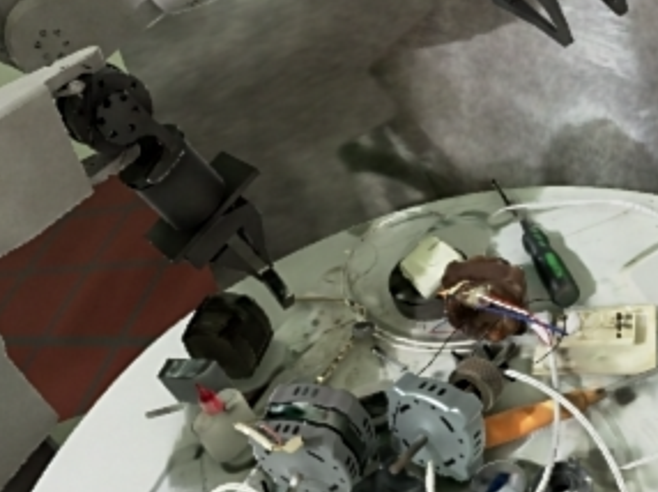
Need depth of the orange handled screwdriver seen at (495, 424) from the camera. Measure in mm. 591 mm.
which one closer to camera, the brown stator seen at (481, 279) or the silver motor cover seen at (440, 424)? The silver motor cover.
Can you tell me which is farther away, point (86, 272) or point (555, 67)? Point (86, 272).
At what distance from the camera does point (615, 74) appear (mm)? 968 mm.
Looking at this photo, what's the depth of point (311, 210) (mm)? 1054 mm.
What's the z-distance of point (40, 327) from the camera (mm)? 2272 mm.
